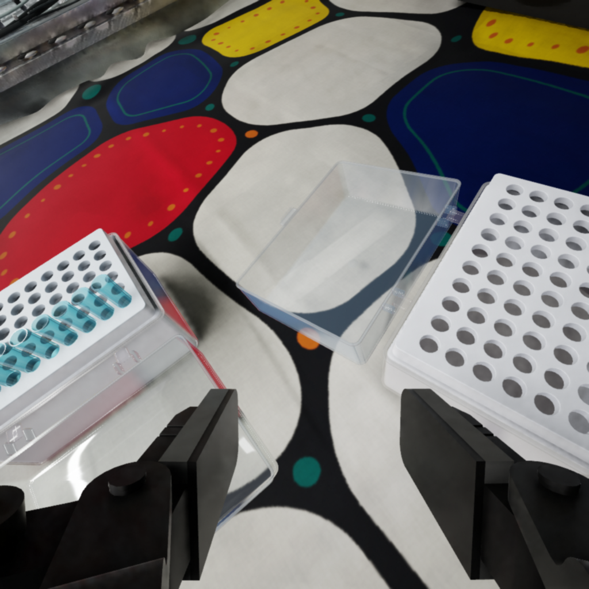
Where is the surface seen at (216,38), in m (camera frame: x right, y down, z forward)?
(-0.108, -0.354, 0.450)

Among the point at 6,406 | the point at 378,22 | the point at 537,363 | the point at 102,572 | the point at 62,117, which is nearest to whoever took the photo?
the point at 102,572

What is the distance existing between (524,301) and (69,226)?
35.8cm

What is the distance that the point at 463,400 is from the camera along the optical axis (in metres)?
0.129

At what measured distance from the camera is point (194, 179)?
0.308m

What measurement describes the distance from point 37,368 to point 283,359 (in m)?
0.128

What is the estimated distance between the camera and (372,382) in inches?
7.36

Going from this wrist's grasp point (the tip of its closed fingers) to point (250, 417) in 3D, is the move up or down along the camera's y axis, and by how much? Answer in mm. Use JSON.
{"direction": "down", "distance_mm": 35}

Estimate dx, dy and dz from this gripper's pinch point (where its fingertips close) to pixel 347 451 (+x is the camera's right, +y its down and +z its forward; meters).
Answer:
(0.021, 0.046, 0.083)

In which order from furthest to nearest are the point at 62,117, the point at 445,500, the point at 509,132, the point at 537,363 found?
the point at 62,117 > the point at 509,132 > the point at 537,363 > the point at 445,500

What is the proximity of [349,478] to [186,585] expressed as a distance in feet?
0.304

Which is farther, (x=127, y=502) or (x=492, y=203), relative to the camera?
(x=492, y=203)

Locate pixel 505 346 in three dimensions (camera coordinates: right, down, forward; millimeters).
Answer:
(82, 20, 126)

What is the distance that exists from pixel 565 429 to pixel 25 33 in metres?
0.612

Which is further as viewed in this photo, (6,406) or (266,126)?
(266,126)

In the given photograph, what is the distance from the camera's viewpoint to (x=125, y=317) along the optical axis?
0.167 m

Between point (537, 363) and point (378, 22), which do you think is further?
point (378, 22)

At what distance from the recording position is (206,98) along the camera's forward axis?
0.376 metres

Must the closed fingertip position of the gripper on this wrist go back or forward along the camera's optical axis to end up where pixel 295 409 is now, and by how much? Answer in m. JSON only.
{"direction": "forward", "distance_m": 0.098}

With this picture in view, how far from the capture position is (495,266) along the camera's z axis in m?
0.143

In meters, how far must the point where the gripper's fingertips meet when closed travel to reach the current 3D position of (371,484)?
0.099

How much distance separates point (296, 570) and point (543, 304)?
0.527ft

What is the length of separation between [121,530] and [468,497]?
0.056 m

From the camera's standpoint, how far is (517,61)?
0.302 meters

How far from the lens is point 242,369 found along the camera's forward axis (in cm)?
20.5

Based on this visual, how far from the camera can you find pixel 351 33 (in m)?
0.388

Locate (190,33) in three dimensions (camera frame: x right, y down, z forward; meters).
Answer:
(-0.149, -0.375, 0.469)
